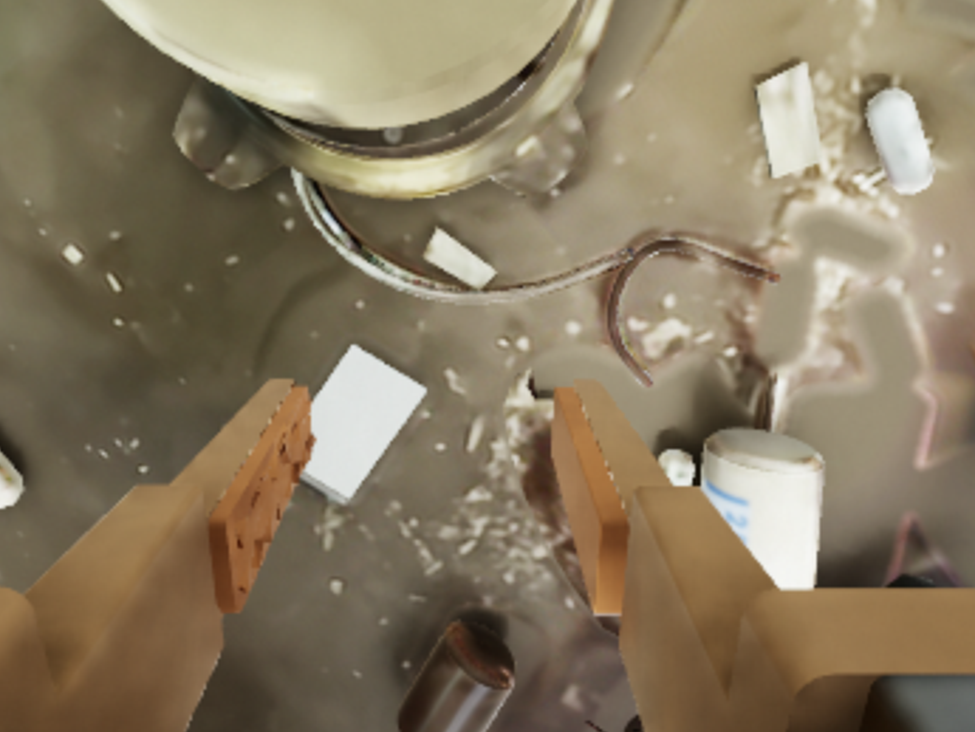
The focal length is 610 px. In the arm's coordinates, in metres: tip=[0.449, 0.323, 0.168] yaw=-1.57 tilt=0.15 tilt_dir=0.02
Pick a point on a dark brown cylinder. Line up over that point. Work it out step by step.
Dark brown cylinder: at (445, 719)
Spot straight below the gripper: (447, 332)
Error right in the image: about 0.000 m
Error up in the image: about -0.104 m
Image right, in the arm's axes = (cos(yaw), sin(yaw)) = (cos(-1.57), sin(-1.57)) = (0.001, -1.000)
Image up, in the arm's axes = (-sin(yaw), cos(yaw)) = (1.000, 0.001)
Move = error right * image right + error up * image up = 0.000 * (0.001, -1.000) + (-0.104) * (1.000, 0.001) = (-0.104, 0.000) m
New position = tip + move = (0.449, 0.323) + (-0.104, 0.000) = (0.345, 0.323) m
Distance to move = sqrt((-0.104)^2 + 0.000^2) = 0.104 m
Lined up before the move (within 0.02 m)? 0.104 >= 0.02, so no
